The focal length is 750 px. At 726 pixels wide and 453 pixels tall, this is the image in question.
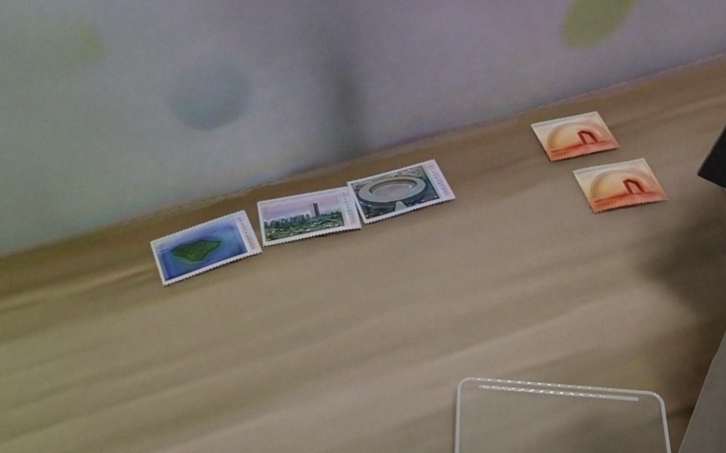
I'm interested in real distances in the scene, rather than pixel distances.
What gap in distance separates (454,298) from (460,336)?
2.1 centimetres

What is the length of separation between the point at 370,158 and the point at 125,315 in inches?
6.06

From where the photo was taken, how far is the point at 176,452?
31.2 cm

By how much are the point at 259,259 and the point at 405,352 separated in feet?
0.29

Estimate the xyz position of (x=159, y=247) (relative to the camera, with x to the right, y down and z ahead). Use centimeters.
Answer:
(-10.4, 1.0, 37.9)

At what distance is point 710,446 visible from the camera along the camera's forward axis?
0.15m

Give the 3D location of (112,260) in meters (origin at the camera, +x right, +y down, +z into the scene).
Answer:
(-0.126, 0.017, 0.376)

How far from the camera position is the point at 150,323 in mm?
352

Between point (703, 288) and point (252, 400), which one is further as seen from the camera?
point (703, 288)

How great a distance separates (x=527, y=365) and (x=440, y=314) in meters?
0.05

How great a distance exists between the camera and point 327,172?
409 millimetres

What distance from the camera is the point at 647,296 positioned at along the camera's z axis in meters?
0.35

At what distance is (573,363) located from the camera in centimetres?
33.1

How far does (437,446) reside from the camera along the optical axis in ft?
1.02

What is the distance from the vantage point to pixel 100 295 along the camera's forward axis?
0.36m

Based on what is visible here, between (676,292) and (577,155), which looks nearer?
(676,292)

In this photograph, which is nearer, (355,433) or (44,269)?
(355,433)
